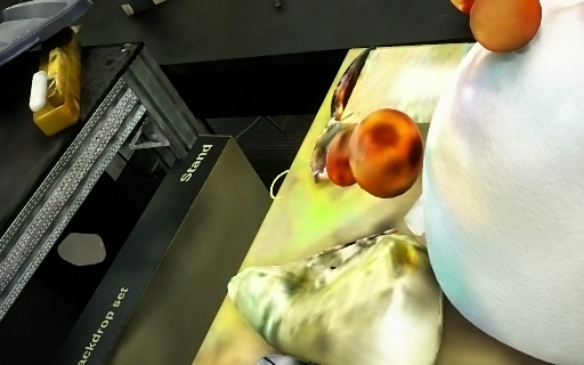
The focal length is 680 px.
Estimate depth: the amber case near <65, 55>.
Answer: 731 mm
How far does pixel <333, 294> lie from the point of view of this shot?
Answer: 476 mm
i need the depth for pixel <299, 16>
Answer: 804 mm
